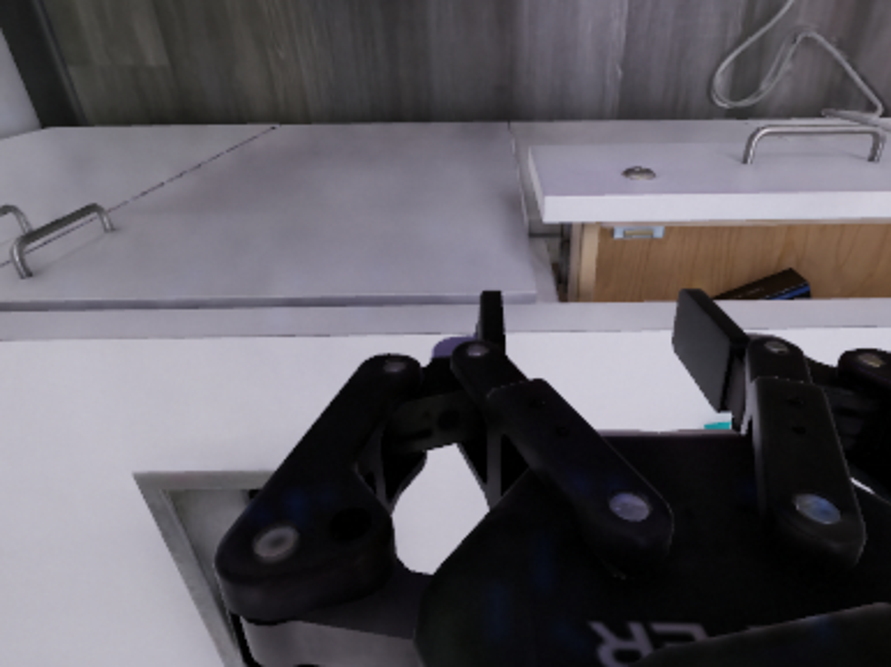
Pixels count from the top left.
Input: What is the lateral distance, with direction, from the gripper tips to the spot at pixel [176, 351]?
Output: left by 9.3 in
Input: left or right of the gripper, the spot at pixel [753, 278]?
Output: right
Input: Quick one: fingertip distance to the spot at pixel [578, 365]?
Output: approx. 7.1 in
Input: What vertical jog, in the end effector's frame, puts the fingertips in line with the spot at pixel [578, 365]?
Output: down by 4.2 in
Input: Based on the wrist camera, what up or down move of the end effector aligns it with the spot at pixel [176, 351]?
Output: down by 3.7 in
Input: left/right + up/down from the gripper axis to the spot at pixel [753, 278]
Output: right by 8.6 in and down by 4.2 in
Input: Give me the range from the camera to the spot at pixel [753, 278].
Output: approx. 19.4 in
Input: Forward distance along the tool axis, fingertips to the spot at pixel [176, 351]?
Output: approx. 5.7 in
